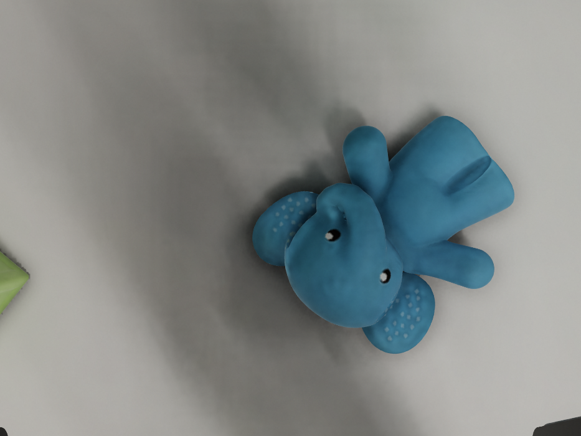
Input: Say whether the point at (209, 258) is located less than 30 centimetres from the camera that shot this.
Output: Yep
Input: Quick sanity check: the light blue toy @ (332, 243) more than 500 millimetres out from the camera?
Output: Nope
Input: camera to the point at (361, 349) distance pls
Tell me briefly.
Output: The range from the camera to the point at (361, 349) is 25.5 centimetres.
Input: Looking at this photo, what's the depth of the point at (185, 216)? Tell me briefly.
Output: The range from the camera to the point at (185, 216) is 25.8 centimetres.
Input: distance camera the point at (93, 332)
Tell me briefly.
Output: The point at (93, 332) sits 26.1 centimetres from the camera.
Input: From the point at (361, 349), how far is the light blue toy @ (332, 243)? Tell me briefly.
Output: The distance from the point at (361, 349) to the light blue toy @ (332, 243) is 5.7 centimetres.
